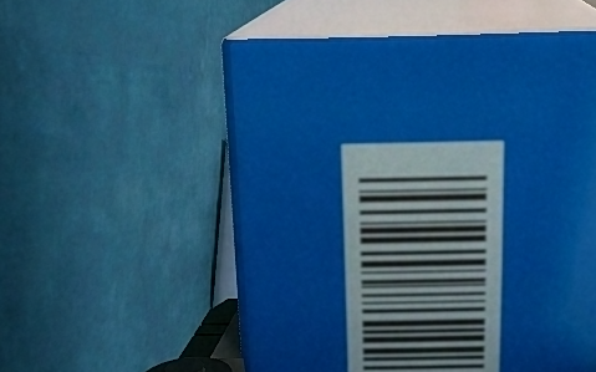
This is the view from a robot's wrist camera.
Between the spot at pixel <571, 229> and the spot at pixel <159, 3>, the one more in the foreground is the spot at pixel <571, 229>.
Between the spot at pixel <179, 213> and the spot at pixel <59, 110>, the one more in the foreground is the spot at pixel <59, 110>.
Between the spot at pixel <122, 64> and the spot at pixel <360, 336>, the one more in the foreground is the spot at pixel <360, 336>.
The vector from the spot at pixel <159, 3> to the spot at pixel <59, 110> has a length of 6 cm.
